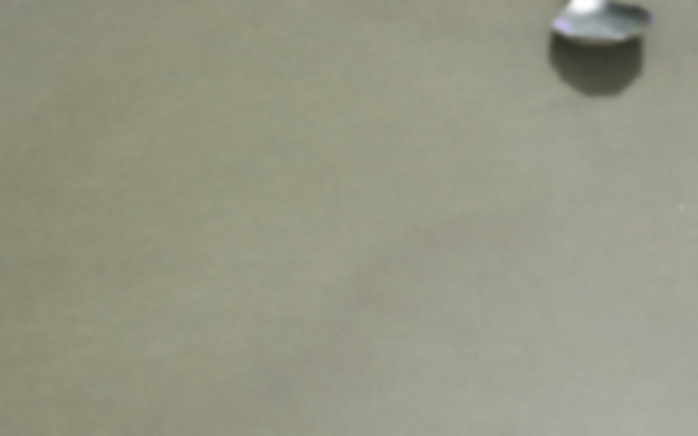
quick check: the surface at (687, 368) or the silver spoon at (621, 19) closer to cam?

the surface at (687, 368)

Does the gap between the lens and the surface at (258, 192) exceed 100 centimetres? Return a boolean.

false

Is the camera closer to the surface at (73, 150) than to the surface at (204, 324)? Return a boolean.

false

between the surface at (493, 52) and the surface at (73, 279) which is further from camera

the surface at (493, 52)

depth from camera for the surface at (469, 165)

approximately 44.5 centimetres

